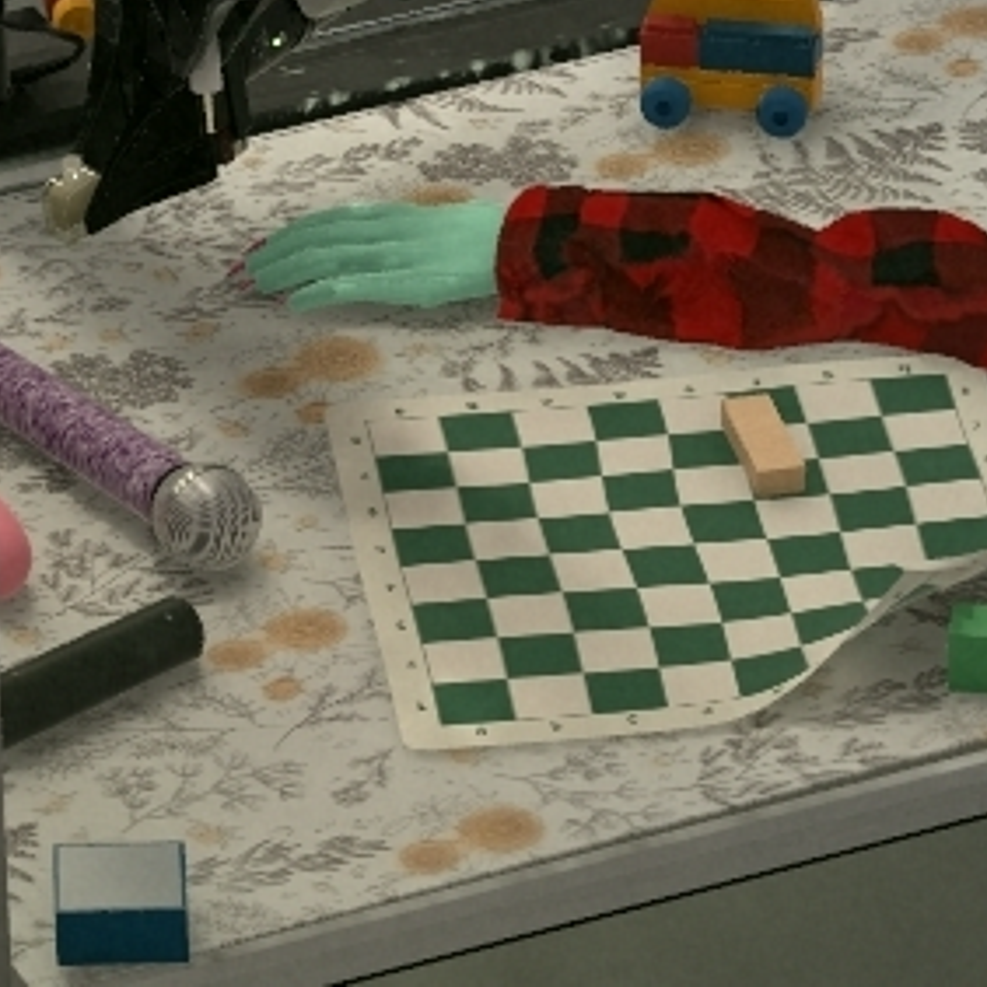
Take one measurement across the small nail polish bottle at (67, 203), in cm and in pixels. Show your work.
Real size ≈ 4.6 cm
Opposite edges: (60, 241), (77, 154)
Size in the image = √((77 − 60)² + (241 − 154)²) = 89 px
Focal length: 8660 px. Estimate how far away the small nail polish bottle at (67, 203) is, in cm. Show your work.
Distance from the camera = focal length × real size ÷ size in the image = 8660 × 4.6 ÷ 89 = 447.6 cm
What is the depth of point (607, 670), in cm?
421.6
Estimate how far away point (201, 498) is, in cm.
428.7
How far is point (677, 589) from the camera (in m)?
4.28
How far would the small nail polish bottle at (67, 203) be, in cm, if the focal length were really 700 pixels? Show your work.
Distance from the camera = focal length × real size ÷ size in the image = 700 × 4.6 ÷ 89 = 36.2 cm
